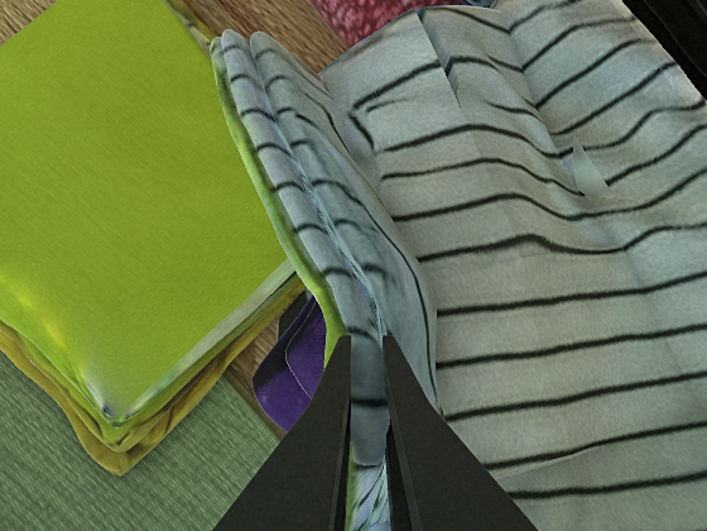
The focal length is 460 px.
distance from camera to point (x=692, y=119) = 20.3 centimetres
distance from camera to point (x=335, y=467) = 8.1 centimetres
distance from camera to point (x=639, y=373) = 19.7 centimetres
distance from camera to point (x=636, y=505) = 17.1 centimetres
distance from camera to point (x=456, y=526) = 6.9 centimetres
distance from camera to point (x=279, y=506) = 7.3 centimetres
